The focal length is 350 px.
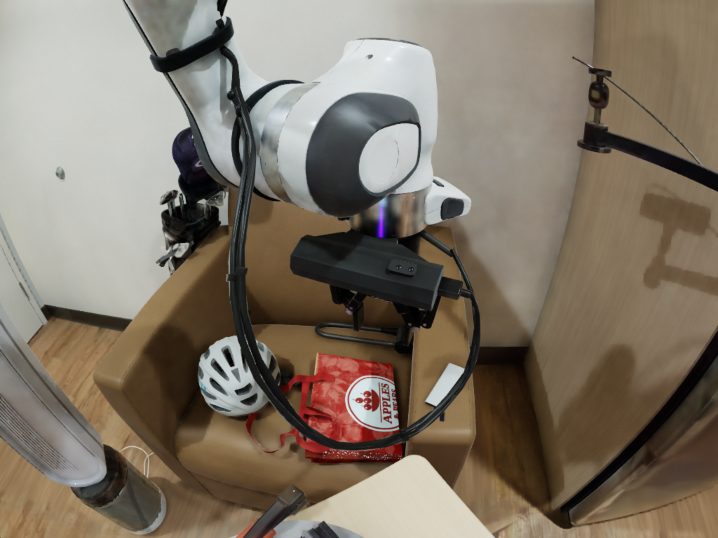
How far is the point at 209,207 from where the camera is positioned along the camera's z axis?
96.0 cm

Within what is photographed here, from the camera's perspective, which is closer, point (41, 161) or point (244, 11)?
point (244, 11)

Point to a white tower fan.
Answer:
(113, 485)

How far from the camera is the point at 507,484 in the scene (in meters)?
0.959

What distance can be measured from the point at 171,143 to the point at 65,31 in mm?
722

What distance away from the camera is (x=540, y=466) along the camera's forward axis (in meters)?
0.992

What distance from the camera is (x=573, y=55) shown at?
733mm

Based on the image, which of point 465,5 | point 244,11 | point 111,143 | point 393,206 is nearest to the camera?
point 393,206

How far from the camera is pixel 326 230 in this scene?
3.135ft

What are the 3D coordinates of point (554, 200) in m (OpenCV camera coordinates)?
(0.626, -0.218, 0.992)

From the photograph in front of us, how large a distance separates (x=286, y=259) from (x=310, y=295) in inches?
5.02

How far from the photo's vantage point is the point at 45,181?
3.867 feet

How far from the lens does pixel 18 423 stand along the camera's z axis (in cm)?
49.4

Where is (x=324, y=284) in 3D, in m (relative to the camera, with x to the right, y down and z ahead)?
(-0.100, 0.045, 1.007)

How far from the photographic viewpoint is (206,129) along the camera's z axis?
24.8 centimetres

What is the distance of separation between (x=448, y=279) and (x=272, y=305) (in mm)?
862

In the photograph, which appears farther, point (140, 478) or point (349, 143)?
point (140, 478)

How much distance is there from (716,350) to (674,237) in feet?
0.787
